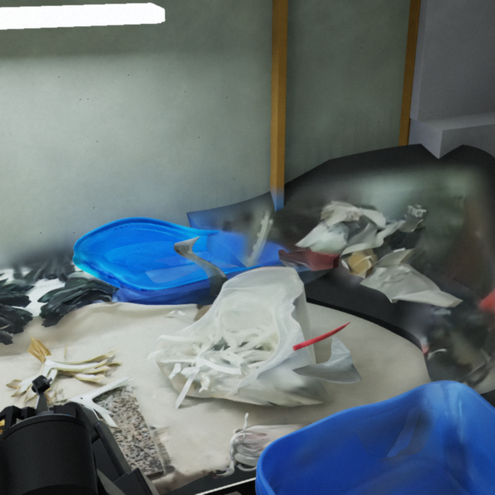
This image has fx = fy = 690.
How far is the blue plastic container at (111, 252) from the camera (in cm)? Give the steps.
Physical size ≈ 23.0 cm
Edge pixels: (138, 290), (150, 217)
Size in the image = √((150 - 138)² + (290 - 217)²) = 74 px
Distance = focal length · physical size / size in the image = 690 · 23.0 / 74 = 214.5 cm
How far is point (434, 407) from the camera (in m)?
1.666
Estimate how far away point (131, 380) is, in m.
1.827
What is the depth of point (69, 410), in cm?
135.1
